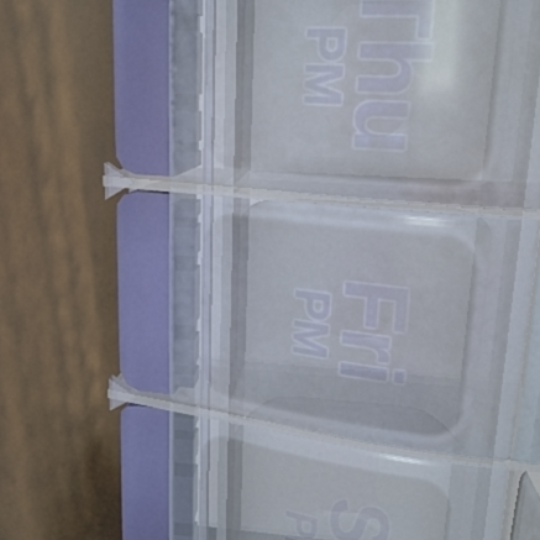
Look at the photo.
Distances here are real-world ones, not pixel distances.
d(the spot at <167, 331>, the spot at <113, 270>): 22 mm.
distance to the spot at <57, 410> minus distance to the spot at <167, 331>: 25 mm.
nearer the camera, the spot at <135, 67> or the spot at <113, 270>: The spot at <135, 67>.
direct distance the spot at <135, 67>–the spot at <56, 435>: 71 mm.
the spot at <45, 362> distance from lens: 114 mm.
